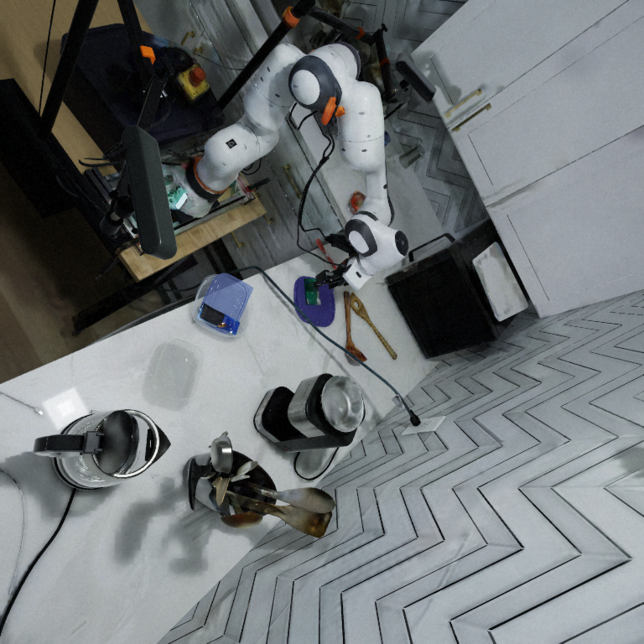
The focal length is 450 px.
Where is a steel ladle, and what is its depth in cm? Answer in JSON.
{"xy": [223, 444], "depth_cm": 85.3}
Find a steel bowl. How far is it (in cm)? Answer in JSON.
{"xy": [333, 400], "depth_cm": 112.0}
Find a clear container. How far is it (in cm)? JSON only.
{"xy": [174, 381], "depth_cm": 113.5}
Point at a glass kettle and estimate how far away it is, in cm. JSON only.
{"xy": [95, 463], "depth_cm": 77.0}
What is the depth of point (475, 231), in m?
1.690
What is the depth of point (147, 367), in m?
1.102
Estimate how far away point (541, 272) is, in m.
1.671
